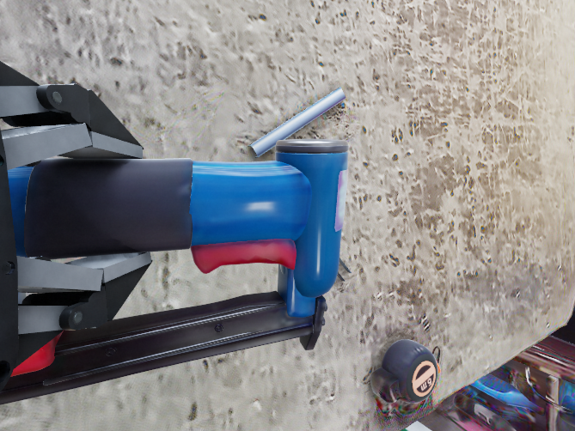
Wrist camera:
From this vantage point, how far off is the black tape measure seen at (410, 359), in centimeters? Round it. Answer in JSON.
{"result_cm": 33}
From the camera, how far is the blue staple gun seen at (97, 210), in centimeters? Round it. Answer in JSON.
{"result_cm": 13}
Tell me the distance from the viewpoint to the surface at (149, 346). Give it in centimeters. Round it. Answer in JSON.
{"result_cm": 16}
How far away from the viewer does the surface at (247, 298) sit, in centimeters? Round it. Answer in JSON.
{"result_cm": 19}
